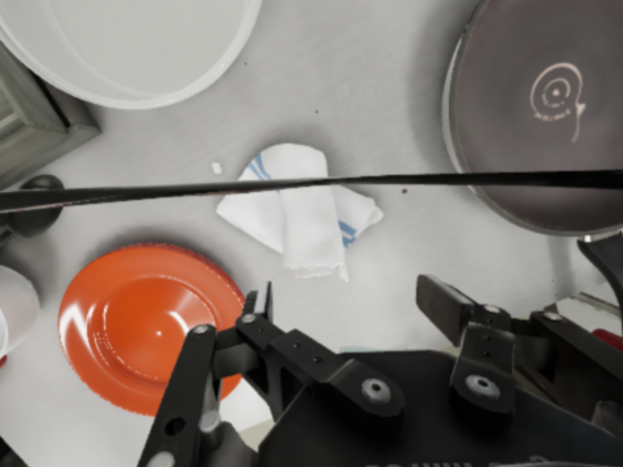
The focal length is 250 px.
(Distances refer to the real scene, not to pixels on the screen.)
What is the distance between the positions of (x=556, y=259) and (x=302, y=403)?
1.528 feet

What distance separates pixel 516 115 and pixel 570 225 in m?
0.143

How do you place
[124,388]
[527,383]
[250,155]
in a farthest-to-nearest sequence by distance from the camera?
[527,383], [124,388], [250,155]

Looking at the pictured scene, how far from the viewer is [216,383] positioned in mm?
98

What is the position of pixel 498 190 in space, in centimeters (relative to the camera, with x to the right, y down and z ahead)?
(22.9, -5.7, 35.7)

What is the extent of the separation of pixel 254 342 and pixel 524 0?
44.3 cm

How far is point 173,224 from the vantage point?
31.6cm

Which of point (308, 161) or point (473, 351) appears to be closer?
point (473, 351)

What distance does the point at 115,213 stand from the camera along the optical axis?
30.2 centimetres

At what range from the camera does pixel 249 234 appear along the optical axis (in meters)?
0.334

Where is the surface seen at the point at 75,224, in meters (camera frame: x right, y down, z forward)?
(-0.319, -0.013, 0.298)

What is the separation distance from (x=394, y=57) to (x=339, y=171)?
0.142 m

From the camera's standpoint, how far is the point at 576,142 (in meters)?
0.356

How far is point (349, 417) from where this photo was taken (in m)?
0.065

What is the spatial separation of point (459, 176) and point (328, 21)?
13.46 inches

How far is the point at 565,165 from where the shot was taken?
36.1 cm

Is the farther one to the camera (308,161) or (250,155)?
(250,155)

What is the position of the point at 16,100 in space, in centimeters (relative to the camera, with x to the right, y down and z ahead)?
(-27.0, -12.1, 19.2)

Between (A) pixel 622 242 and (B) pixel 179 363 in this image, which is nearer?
(B) pixel 179 363

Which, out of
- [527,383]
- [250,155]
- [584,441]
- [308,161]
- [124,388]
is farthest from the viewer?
[527,383]

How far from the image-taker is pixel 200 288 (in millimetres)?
315

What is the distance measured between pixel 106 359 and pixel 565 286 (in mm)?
655

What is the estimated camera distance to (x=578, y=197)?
368mm
